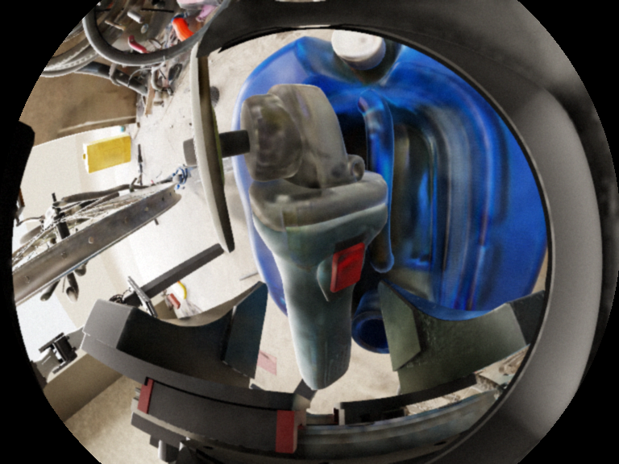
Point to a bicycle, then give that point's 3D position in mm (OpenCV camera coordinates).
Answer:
[74,250], at (-240, 19, 123)

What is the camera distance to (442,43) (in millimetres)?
9

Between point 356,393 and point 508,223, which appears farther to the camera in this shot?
point 356,393

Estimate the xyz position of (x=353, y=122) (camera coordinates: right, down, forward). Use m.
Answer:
(0.034, -0.086, 0.151)

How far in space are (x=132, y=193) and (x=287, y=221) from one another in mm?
647

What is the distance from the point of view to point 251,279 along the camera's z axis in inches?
37.55

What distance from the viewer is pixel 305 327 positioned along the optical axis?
0.14 metres

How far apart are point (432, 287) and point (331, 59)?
0.683ft

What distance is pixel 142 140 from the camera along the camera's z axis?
3.457ft

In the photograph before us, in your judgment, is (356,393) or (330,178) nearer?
(330,178)

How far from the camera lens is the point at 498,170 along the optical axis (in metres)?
0.09

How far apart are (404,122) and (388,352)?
0.684 feet

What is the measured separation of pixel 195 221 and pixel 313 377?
104.2cm

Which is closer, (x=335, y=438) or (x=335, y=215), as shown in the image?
(x=335, y=438)

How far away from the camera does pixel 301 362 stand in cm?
17.6

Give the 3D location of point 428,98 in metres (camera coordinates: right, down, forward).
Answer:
(0.076, -0.085, 0.104)

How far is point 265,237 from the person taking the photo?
105 millimetres

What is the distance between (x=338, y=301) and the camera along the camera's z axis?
5.27 inches

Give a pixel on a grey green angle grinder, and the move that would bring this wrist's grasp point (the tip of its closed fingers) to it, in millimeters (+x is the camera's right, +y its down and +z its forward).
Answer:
(326,235), offset (0, -31, -48)
